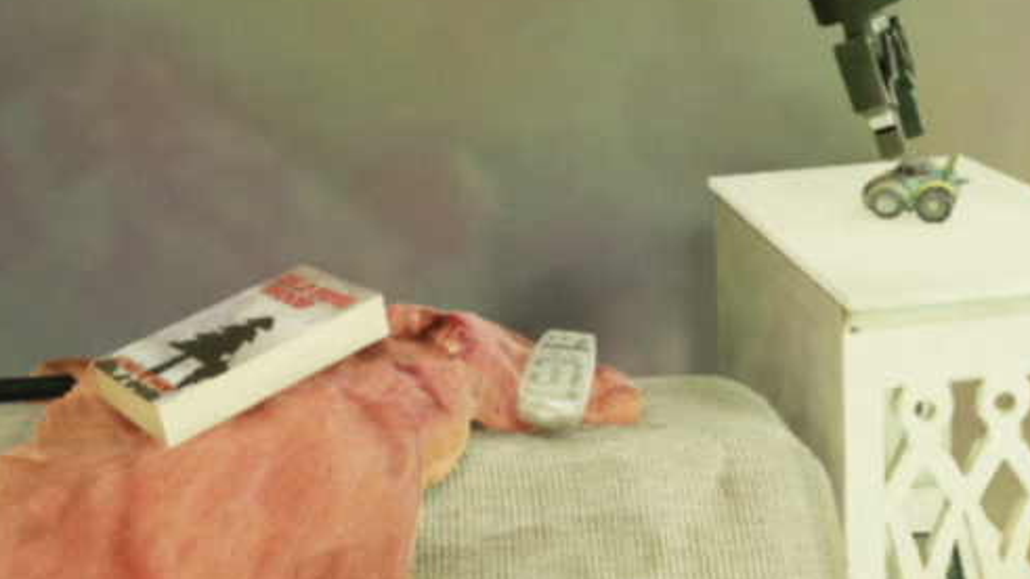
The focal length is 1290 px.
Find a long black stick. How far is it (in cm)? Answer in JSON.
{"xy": [55, 391], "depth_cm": 97.8}
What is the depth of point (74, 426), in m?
0.882
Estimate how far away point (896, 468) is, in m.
0.946
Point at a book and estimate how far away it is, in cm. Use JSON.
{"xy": [149, 380], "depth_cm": 82.6}
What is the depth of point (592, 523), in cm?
80.5
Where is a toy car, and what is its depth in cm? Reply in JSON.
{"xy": [890, 194], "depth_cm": 107.9}
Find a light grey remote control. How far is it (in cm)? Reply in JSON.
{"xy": [565, 374], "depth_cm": 88.7}
